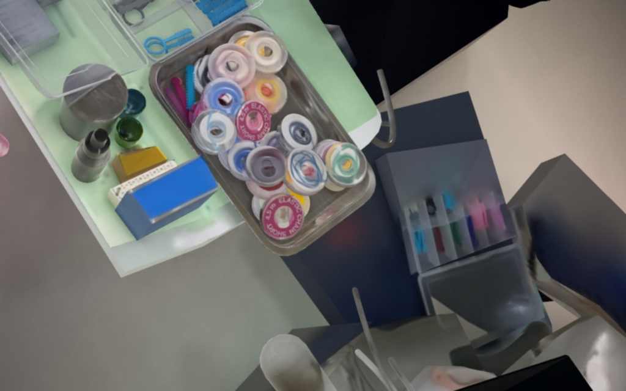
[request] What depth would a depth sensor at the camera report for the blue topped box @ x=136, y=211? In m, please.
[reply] approximately 0.821 meters
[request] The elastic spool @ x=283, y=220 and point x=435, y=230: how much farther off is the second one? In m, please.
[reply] approximately 0.612 meters
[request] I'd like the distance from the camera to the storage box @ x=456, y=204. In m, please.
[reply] approximately 1.570 meters
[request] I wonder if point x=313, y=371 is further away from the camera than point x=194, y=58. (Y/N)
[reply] Y
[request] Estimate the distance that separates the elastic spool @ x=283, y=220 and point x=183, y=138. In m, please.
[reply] approximately 0.160 meters
